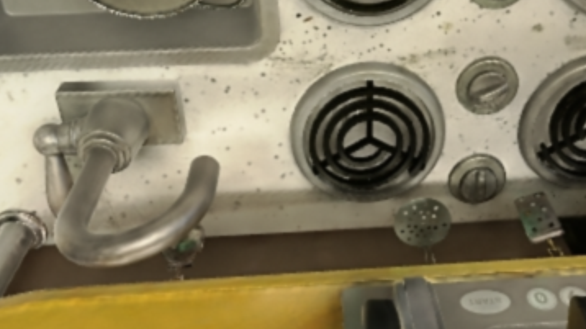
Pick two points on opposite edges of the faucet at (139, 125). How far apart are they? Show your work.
Physical span ≈ 8.4 cm
Endpoints: (70, 128), (184, 124)
Span in pixels = √((184 - 70)² + (128 - 124)²) = 114 px
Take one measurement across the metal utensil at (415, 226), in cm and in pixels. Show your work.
Physical span ≈ 4.5 cm
Endpoints: (394, 218), (444, 237)
Span in pixels = √((444 - 394)² + (237 - 218)²) = 53 px
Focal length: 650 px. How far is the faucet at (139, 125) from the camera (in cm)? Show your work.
Distance from the camera = focal length · physical span / span in pixels = 650 · 8.4 / 114 = 47.9 cm
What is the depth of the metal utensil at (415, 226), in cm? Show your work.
Distance from the camera = focal length · physical span / span in pixels = 650 · 4.5 / 53 = 55.2 cm
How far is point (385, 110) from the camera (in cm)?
53.6
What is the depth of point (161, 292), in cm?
31.4
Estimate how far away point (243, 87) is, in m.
0.530
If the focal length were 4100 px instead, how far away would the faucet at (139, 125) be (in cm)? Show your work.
Distance from the camera = focal length · physical span / span in pixels = 4100 · 8.4 / 114 = 302.1 cm
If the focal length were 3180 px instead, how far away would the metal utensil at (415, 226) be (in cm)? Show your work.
Distance from the camera = focal length · physical span / span in pixels = 3180 · 4.5 / 53 = 270.0 cm
